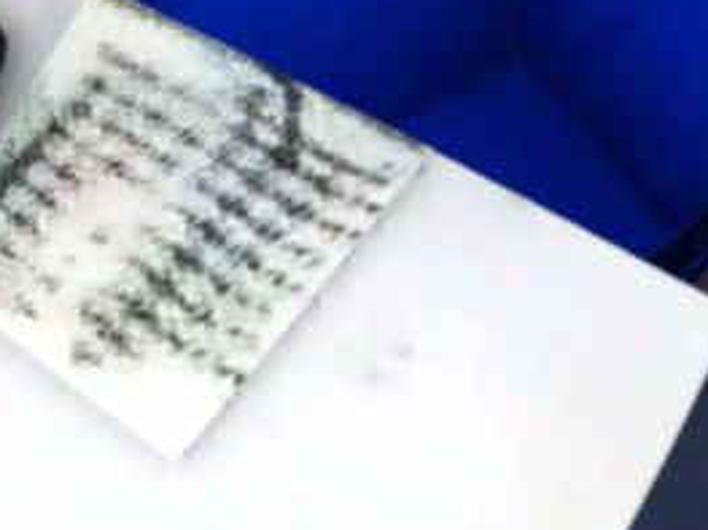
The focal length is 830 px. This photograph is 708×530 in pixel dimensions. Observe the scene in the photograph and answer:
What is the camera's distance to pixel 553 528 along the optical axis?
0.554ft

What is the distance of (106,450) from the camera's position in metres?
0.182

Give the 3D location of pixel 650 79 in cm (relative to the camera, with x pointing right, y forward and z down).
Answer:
(31.5, 82.8, -19.1)

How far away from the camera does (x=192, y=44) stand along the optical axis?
0.708ft

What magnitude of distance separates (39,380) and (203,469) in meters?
0.046

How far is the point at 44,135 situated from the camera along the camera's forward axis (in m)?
0.210

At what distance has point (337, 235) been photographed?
193mm

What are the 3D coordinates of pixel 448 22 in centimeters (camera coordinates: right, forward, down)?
(10.8, 91.3, -27.4)

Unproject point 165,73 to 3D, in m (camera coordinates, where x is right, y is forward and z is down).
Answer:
(-0.050, 0.213, -0.050)

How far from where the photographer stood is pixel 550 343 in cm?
18.3

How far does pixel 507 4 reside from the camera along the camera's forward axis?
0.951 m

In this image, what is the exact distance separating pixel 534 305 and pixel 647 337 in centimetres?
2.7

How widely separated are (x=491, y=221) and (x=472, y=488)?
0.203ft

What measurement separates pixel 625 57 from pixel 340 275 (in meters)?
0.751

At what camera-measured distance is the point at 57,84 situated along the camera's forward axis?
0.706 ft

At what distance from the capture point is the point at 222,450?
0.180 m
